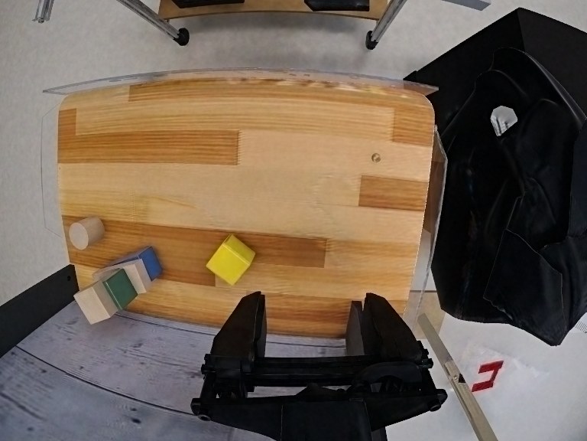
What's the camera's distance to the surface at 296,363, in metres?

0.117 m.

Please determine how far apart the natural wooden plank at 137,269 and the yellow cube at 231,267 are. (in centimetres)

8.8 cm.

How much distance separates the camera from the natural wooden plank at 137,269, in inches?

9.6 in.

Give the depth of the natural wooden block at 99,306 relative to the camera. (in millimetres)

204 mm.

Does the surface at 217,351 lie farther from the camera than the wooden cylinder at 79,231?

No.

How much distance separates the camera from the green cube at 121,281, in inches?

9.2 in.

